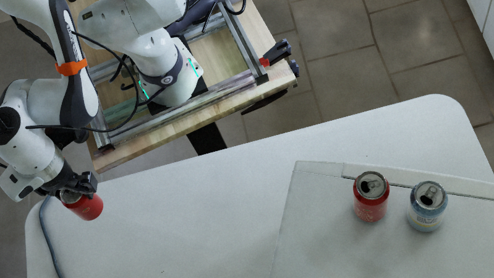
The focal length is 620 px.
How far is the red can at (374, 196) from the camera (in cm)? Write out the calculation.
Physical size ≈ 6.4 cm
Edges: (353, 196), (388, 196)
Size in the image = 388 - 353 = 35 px
Distance = focal length · physical size / size in the image = 620 · 6.4 / 35 = 113.4 cm
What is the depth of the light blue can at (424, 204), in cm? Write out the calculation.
Physical size ≈ 6.3 cm
Edges: (409, 200), (444, 211)
Size in the image = √((444 - 409)² + (211 - 200)²) = 37 px
Distance = focal length · physical size / size in the image = 620 · 6.3 / 37 = 105.6 cm
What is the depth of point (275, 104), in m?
2.571
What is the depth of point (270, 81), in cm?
174.4
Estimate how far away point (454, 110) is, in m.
1.621
